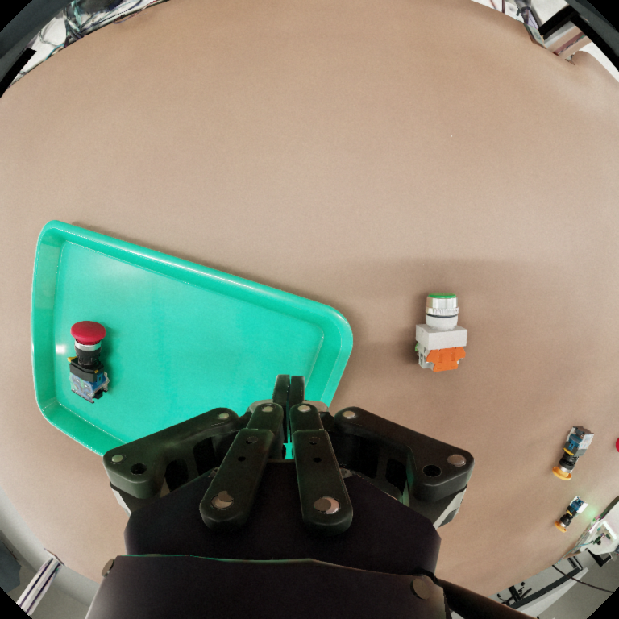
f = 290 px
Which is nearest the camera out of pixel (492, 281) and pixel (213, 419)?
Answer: pixel (213, 419)
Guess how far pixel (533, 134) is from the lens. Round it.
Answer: 0.20 metres
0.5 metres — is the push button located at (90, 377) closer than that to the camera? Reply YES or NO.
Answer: YES
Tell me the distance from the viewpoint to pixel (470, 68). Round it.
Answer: 0.19 metres
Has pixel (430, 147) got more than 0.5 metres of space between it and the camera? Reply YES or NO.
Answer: NO
